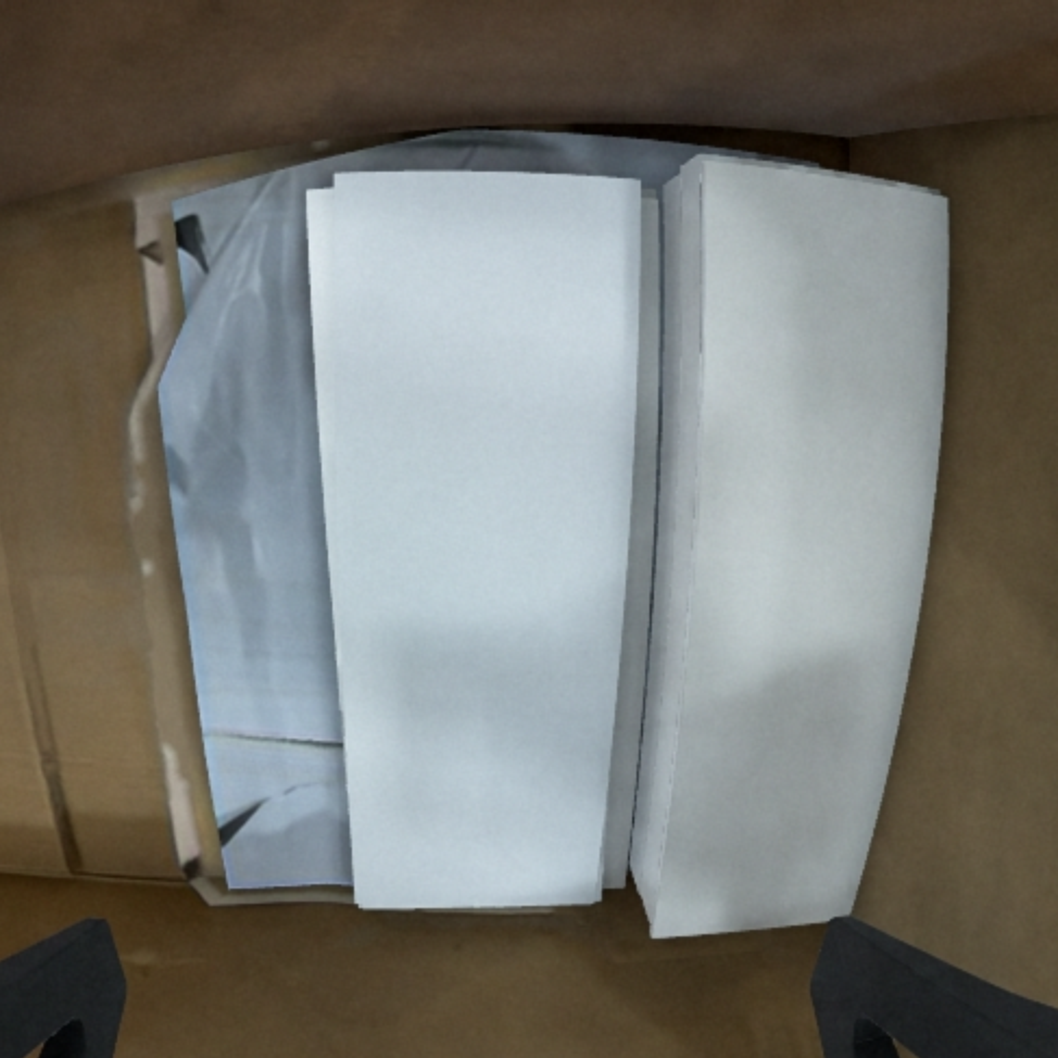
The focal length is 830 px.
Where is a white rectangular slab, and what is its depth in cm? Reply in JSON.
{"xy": [515, 279], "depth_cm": 24.2}
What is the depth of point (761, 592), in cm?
23.9
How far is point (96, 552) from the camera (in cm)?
30.7
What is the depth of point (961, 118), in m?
0.178
